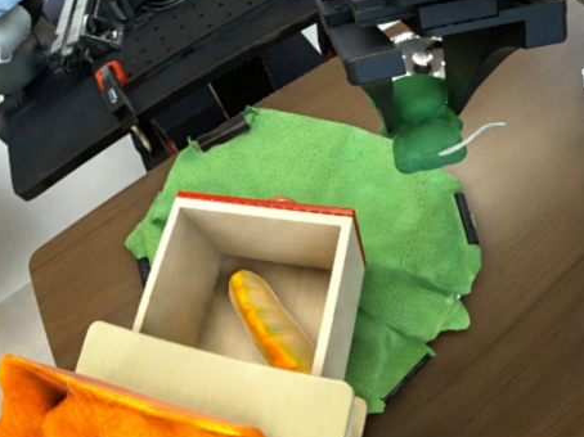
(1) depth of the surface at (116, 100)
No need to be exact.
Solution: 16in
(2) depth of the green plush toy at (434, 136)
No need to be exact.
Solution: 9in
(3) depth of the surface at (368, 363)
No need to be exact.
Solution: 12in
